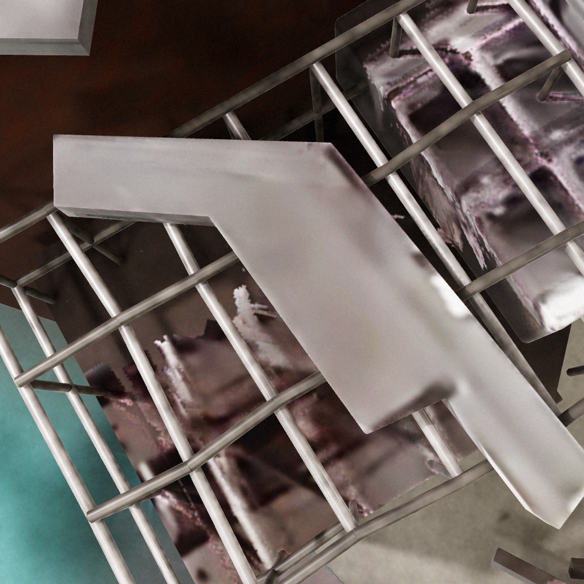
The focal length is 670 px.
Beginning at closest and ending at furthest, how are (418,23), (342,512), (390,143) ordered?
(342,512) < (418,23) < (390,143)

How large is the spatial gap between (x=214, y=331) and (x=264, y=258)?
0.191 m

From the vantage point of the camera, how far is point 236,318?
22.93 inches

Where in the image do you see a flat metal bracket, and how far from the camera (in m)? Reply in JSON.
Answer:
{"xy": [291, 190], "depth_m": 0.413}

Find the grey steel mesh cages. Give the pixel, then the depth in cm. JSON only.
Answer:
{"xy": [283, 415], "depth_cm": 41.5}

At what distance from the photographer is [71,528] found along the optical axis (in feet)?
3.352

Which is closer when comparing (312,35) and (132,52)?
(132,52)

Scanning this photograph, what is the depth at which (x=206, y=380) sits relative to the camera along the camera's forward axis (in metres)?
0.574

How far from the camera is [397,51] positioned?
50.8cm

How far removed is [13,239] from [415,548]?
71.1 centimetres

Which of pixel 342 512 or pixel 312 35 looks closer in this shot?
pixel 342 512

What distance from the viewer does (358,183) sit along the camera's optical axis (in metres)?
0.410

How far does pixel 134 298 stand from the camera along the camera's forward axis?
59.3 cm

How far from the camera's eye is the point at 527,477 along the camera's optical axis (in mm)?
371

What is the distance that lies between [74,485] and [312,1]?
1.360 ft

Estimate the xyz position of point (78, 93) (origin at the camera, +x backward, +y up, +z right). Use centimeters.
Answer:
(-48.9, 14.5, -15.7)

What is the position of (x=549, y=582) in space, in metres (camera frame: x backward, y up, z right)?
(-0.838, -0.364, 0.323)

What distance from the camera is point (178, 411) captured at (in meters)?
0.571

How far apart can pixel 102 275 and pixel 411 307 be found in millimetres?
318
